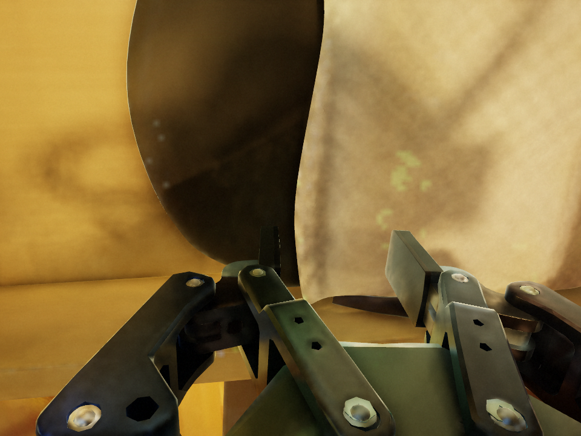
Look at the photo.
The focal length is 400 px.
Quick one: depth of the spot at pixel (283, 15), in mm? It's about 167 mm away.
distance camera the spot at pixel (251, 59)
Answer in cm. The depth is 17.1 cm.
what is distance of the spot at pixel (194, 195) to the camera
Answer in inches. It's 7.3 in away.
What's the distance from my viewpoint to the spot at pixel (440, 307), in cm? About 11.5 cm from the camera.
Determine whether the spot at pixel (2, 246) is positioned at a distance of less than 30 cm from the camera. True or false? true
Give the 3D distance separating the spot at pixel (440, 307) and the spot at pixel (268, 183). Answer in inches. Best guess: 3.9 in.
